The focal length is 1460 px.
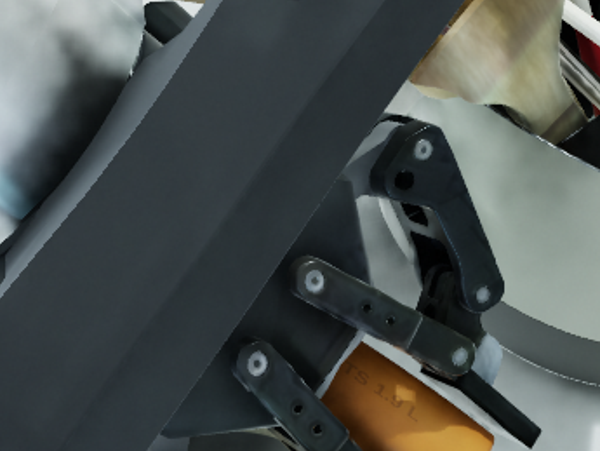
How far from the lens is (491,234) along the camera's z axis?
56.6 centimetres

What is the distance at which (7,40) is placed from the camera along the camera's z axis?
0.306 meters

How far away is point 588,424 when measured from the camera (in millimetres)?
614

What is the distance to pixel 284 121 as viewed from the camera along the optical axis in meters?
0.275

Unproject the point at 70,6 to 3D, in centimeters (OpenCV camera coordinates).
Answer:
(-4.9, -4.7, 31.7)

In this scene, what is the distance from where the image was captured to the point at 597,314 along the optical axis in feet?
1.872

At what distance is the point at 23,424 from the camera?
10.66 inches

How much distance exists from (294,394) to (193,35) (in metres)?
0.120

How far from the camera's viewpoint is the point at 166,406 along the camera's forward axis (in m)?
0.280

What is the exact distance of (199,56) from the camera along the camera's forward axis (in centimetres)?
29.2

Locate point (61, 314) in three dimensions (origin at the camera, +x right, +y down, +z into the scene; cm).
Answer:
(-4.5, 1.7, 27.9)

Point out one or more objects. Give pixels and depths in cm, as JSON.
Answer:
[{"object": "wooden spatula", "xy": [520, 77], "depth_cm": 46.9}]
